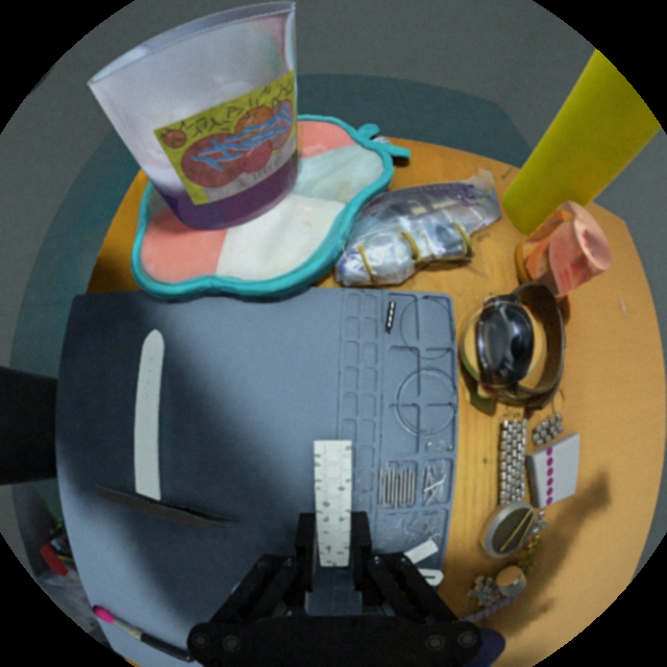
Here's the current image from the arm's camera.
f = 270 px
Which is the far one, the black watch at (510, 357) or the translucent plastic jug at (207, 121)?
The black watch.

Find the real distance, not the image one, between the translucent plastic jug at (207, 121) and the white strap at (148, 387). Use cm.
Around 13.6 cm.

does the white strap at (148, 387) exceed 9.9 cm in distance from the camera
Yes.

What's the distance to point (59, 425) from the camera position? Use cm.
Around 11.9 cm.

